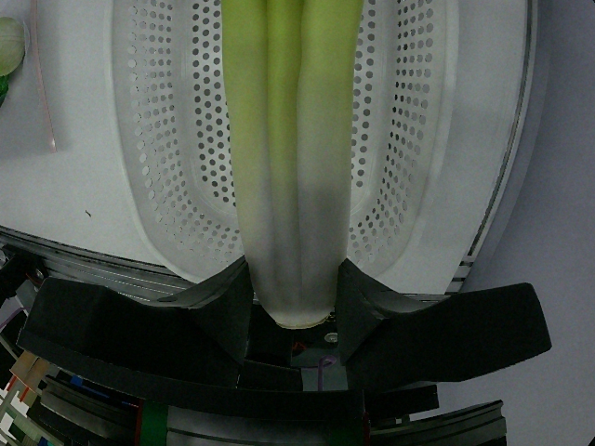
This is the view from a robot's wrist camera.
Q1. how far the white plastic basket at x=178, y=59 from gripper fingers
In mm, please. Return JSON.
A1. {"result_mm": 212}

